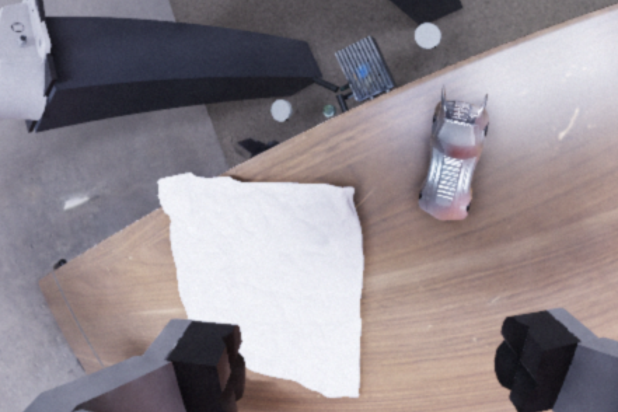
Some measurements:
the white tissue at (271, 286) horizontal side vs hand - left
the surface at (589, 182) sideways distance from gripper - 14 cm right
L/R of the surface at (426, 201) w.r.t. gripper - right
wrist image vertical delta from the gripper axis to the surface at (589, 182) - 2 cm up
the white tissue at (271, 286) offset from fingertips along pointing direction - 19 cm
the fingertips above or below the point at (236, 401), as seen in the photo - above
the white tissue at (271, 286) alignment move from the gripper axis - 6 cm left, then 8 cm down
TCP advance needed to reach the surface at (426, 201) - 13 cm
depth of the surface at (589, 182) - 16 cm
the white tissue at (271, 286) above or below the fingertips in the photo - above
